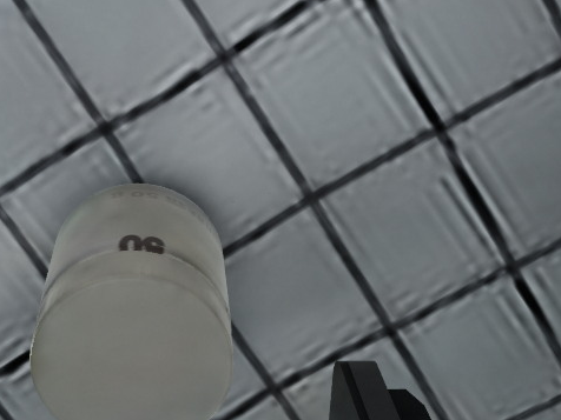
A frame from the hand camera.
Q1. How far must I translate sideways so my jaws align with the whitish jar at (138, 214)?
A1. Roughly 2 mm to the right.

Q2. How far are the gripper fingertips from pixel (286, 150)?
A2. Estimated at 101 mm.

Q3. Is the gripper going to be short of the whitish jar at (138, 214) even after moving 30 mm in the direction it points?
A3. yes

Q4. Hey, is the hand aimed at pixel (133, 60) to within about 20 mm?
A4. no

